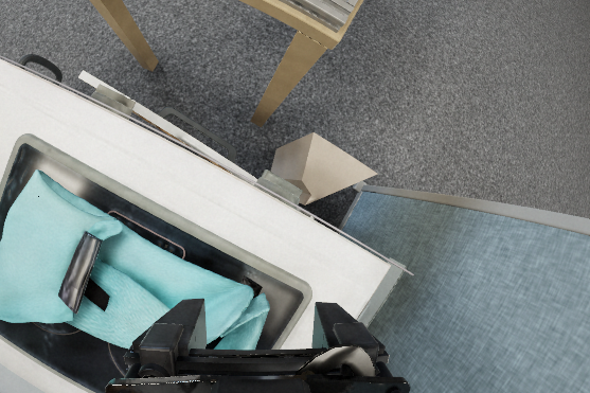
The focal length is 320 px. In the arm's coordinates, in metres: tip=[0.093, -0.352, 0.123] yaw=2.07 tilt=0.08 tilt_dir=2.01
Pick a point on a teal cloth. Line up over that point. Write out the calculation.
Teal cloth: pixel (43, 244)
Going straight down, the gripper lands at: (245, 267)
Offset right in the picture ≈ -0.150 m
Offset up in the picture ≈ 0.023 m
Picture right, in the arm's axes = (cos(yaw), sin(yaw)) = (cos(2.07), sin(2.07)) = (-0.479, 0.878)
Picture up, in the arm's axes = (-sin(yaw), cos(yaw)) = (-0.878, -0.479)
Move = offset right × picture right + offset up × picture up = -0.150 × (-0.479, 0.878) + 0.023 × (-0.878, -0.479) = (0.052, -0.143) m
New position = tip + move = (0.093, -0.352) + (0.052, -0.143) = (0.145, -0.495) m
Distance to move = √(0.052² + (-0.143)²) = 0.152 m
Lined up before moving (within 0.02 m)? 0.152 ≥ 0.02, so no
